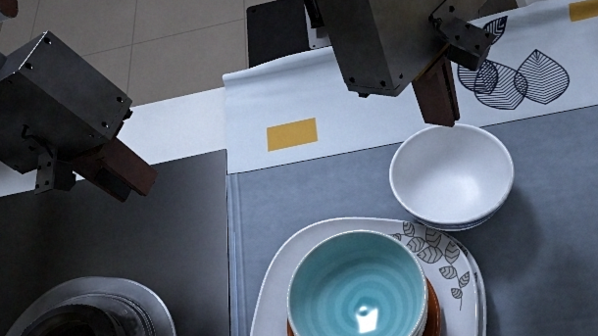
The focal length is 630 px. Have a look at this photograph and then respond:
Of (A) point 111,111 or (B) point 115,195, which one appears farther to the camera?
(B) point 115,195

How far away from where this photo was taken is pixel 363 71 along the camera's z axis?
424 millimetres

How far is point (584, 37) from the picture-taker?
0.71 metres

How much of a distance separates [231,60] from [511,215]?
1534 mm

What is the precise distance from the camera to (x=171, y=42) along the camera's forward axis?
2157 millimetres

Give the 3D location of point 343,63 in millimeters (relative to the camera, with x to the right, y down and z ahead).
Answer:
(31, -72, 431)

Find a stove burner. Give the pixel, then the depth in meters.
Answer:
(105, 333), 0.621 meters

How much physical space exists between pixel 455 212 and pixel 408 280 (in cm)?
11.9

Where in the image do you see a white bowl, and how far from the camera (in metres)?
(432,184), 0.650 metres

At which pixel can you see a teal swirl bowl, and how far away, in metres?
(340,315), 0.553 metres

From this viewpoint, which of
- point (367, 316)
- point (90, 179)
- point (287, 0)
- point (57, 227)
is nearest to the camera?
point (367, 316)

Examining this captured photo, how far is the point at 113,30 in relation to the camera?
7.428 feet

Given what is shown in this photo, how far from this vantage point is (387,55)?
1.323 ft

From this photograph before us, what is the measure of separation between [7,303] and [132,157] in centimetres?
27.4

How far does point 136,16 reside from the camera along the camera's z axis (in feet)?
7.47

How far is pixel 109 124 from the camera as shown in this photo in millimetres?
507

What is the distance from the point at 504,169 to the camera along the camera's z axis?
0.60m

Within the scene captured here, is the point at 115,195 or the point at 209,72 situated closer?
the point at 115,195

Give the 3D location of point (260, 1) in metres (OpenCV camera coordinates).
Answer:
(-0.130, -0.569, 2.158)

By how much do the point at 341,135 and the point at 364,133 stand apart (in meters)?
0.03
